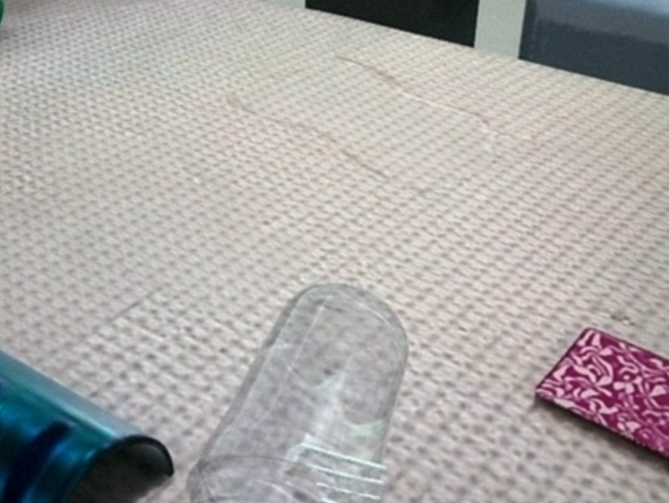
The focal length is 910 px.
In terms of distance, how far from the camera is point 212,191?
1.755 feet

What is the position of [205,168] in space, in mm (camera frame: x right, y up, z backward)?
(-79, 51, -557)

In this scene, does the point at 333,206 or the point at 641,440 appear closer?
the point at 641,440

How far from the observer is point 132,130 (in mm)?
599

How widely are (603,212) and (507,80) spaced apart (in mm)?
186

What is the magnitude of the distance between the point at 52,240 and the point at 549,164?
30.1cm

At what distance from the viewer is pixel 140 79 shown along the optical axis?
667 mm

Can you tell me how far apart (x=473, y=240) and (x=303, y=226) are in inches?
3.67

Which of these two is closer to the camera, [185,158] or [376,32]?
[185,158]

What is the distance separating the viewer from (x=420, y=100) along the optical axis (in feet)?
2.118

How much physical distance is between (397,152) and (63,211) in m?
0.210

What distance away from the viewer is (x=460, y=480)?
359 mm

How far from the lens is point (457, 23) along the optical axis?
989 mm

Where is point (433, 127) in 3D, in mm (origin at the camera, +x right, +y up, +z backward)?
(66, 83, -611)

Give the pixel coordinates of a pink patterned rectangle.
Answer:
[656,412]

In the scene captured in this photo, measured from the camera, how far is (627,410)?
1.264ft

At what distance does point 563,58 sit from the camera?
35.33 inches

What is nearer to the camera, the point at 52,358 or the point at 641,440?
the point at 641,440

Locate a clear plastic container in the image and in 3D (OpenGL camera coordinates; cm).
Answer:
(323,382), at (-0.4, -4.5, -31.9)
